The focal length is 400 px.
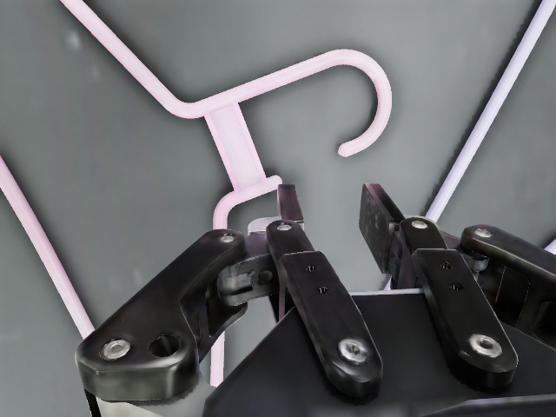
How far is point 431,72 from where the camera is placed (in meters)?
0.215

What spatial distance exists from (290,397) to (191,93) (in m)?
0.161

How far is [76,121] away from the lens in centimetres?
19.4

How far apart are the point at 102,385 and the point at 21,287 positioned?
16.5 cm

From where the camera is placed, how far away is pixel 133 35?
7.42 inches

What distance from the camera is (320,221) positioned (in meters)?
0.226

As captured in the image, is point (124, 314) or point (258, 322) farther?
point (258, 322)

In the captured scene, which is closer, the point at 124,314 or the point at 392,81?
the point at 124,314

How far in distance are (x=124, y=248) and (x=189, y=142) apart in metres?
0.066

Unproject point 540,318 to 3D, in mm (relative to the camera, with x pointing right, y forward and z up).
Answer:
(76, 116, -32)

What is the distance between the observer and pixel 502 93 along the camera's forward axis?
8.49 inches

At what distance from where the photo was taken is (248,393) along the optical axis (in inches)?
2.97

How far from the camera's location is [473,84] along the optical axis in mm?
220

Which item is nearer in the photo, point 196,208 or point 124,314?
point 124,314

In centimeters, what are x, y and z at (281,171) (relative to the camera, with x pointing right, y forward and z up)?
(0.2, 21.6, 2.0)

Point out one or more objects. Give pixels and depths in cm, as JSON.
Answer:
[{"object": "purple clothes hanger", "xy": [539, 16], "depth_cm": 20.9}, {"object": "pink clothes hanger", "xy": [225, 106], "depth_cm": 19.7}]

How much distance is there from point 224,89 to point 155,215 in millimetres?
74

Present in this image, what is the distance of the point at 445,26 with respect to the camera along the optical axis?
21.0cm
